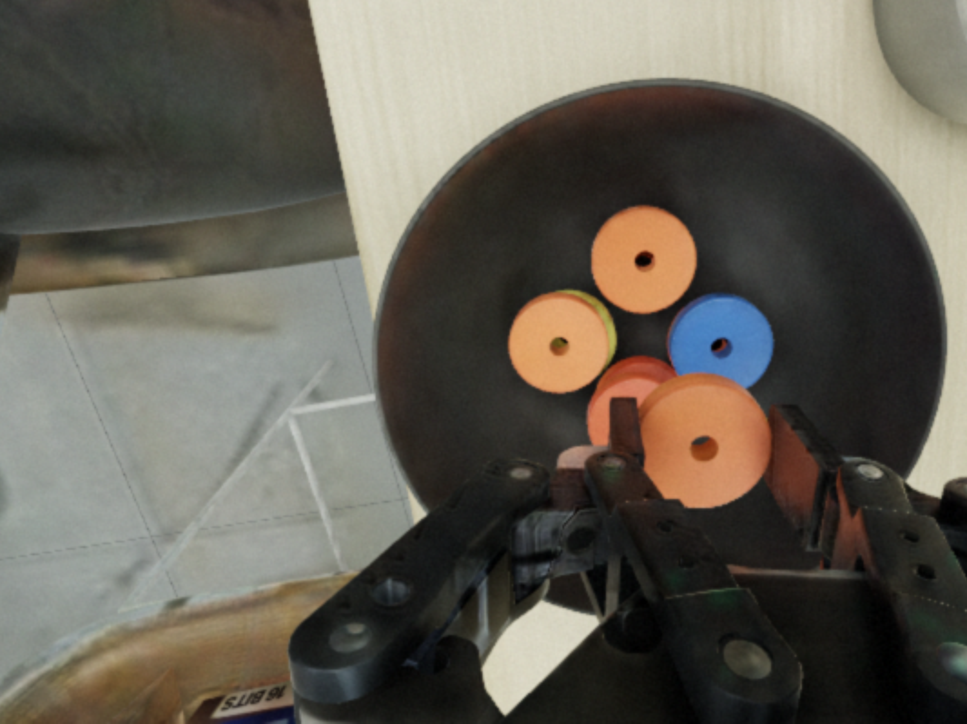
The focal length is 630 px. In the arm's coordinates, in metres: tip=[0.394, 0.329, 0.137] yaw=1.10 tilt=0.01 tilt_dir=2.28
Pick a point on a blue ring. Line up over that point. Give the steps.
Blue ring: at (701, 320)
Going straight down, the gripper lands at: (661, 347)
Gap right in the image ≈ 0.011 m
Gap up in the image ≈ 0.017 m
Image right, in the arm's axes = (cos(yaw), sin(yaw)) = (cos(1.10), sin(1.10)) = (0.454, 0.891)
Image up, in the arm's axes = (-sin(yaw), cos(yaw)) = (-0.891, 0.454)
Move = gap right × image right + gap up × image up = 0.011 × (0.454, 0.891) + 0.017 × (-0.891, 0.454) = (-0.010, 0.018) m
New position = tip + move = (0.394, 0.329) + (-0.010, 0.018) = (0.384, 0.347) m
Length of the move = √((-0.010)² + 0.018²) = 0.021 m
Lined up before the move (within 0.02 m)? 0.021 ≥ 0.02, so no
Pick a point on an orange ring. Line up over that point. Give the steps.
Orange ring: at (626, 225)
Going straight down, the gripper lands at: (661, 347)
Gap right in the image ≈ -0.018 m
Gap up in the image ≈ 0.049 m
Image right, in the arm's axes = (cos(yaw), sin(yaw)) = (cos(1.10), sin(1.10)) = (0.454, 0.891)
Image up, in the arm's axes = (-sin(yaw), cos(yaw)) = (-0.891, 0.454)
Move = gap right × image right + gap up × image up = -0.018 × (0.454, 0.891) + 0.049 × (-0.891, 0.454) = (-0.052, 0.006) m
New position = tip + move = (0.394, 0.329) + (-0.052, 0.006) = (0.342, 0.335) m
Length of the move = √((-0.052)² + 0.006²) = 0.052 m
Lined up before the move (within 0.02 m)? 0.052 ≥ 0.02, so no
